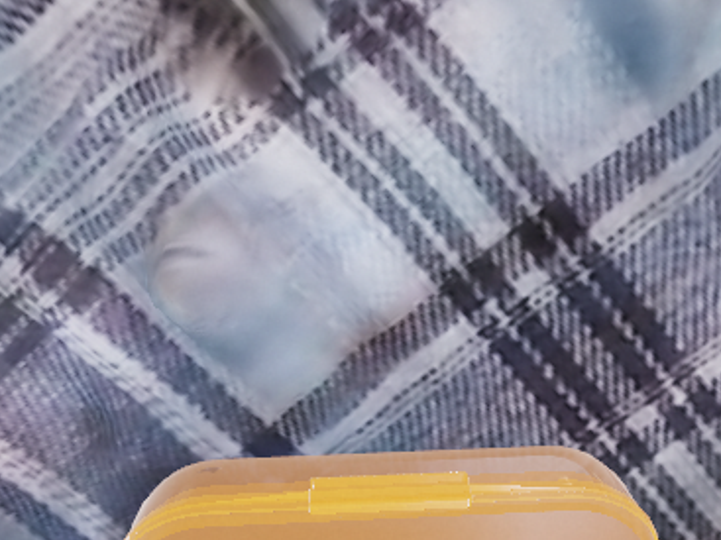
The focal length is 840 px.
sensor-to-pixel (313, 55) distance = 81 mm.
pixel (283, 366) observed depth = 98 mm.
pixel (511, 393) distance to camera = 102 mm.
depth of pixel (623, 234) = 94 mm.
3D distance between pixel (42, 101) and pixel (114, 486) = 49 mm.
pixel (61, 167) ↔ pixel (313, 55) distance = 28 mm.
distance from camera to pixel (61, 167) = 86 mm.
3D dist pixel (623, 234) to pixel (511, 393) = 24 mm.
